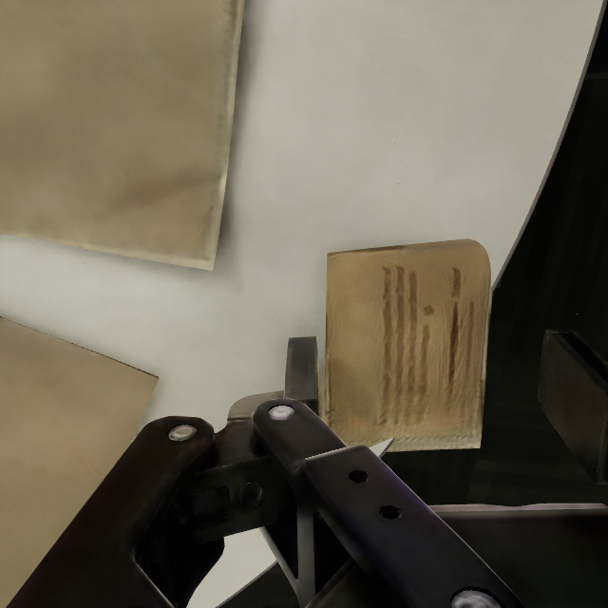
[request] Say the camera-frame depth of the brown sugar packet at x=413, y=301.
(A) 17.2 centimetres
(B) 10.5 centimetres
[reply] (A) 17.2 centimetres
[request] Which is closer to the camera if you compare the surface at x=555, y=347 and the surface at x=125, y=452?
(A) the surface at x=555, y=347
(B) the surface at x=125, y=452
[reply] (B) the surface at x=125, y=452
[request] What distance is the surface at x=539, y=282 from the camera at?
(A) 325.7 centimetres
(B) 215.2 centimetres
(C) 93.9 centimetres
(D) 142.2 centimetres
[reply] (C) 93.9 centimetres
